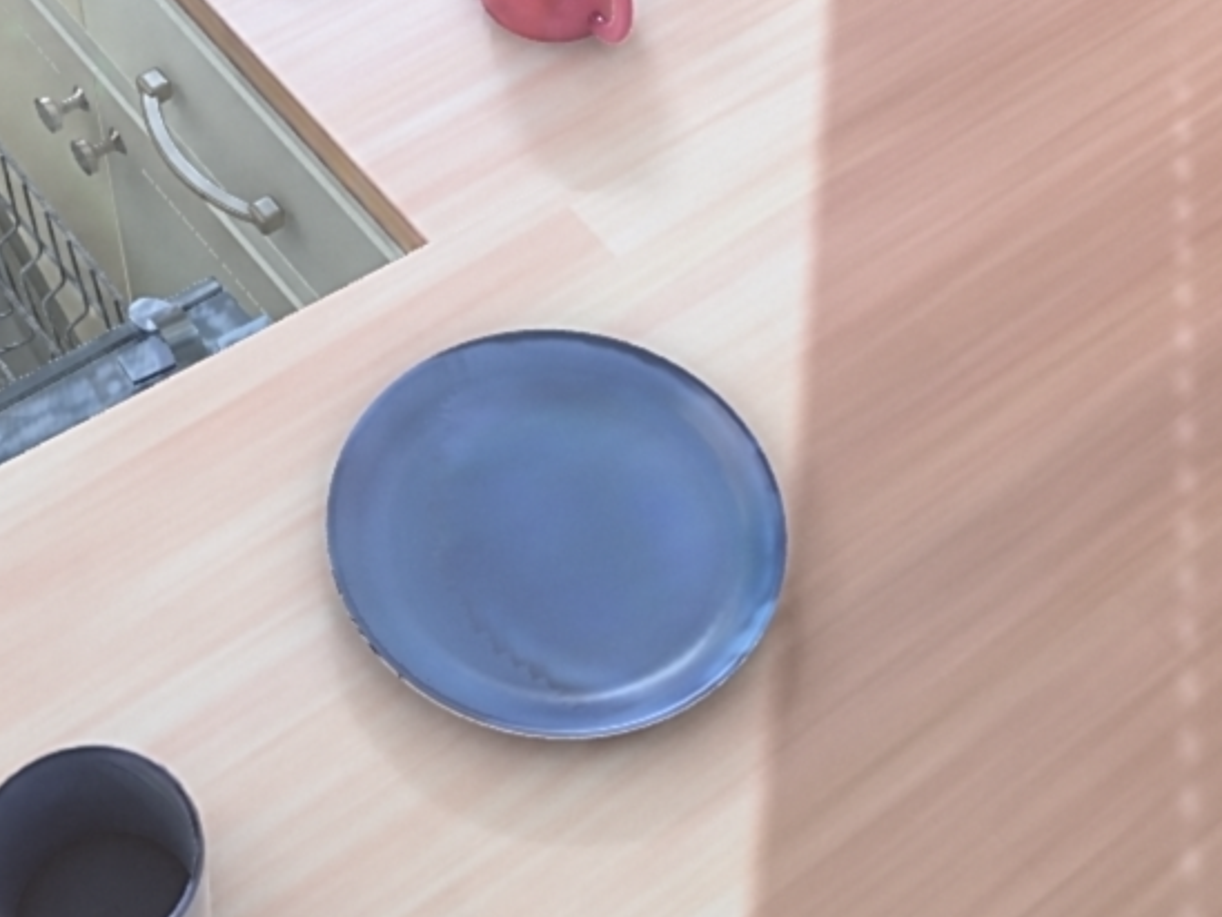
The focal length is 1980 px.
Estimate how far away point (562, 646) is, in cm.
87.4
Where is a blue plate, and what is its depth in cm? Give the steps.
Pixel: (653, 530)
Edge pixels: (327, 534), (787, 534)
Size in pixels = 787 - 327 = 460 px
Real size ≈ 20.7 cm
Depth = focal length · real size / size in pixels = 1980 · 20.7 / 460 = 89.1 cm
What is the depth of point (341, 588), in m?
0.863
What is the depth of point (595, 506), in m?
0.912
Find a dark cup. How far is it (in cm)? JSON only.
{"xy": [45, 873], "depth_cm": 80.1}
